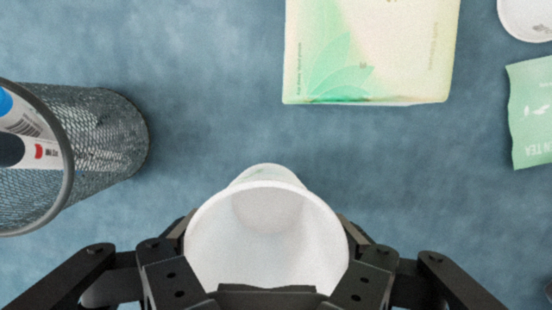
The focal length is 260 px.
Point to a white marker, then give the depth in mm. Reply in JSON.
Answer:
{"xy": [43, 158], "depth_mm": 124}

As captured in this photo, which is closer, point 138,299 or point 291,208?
point 138,299

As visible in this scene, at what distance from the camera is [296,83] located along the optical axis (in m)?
0.154

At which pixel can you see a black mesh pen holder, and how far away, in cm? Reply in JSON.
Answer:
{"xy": [107, 101], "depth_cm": 18.9}

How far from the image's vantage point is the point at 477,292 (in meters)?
0.081

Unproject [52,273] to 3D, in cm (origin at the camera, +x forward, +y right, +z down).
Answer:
(8.1, -7.0, 3.7)

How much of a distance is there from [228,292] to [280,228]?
0.116 m

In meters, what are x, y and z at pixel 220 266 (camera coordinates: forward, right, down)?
(0.140, -0.030, 0.060)

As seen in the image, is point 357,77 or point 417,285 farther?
point 357,77

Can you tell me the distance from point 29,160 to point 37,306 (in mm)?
78

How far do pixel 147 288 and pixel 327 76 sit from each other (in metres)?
0.134

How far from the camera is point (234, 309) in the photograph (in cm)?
7.1

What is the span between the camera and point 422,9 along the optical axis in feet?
0.469

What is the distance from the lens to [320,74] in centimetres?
15.3

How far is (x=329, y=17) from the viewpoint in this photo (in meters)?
0.146

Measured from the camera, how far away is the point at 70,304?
0.074 meters

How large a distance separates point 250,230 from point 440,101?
0.151m

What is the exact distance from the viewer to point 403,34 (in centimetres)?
14.7

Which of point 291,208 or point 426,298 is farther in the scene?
point 291,208
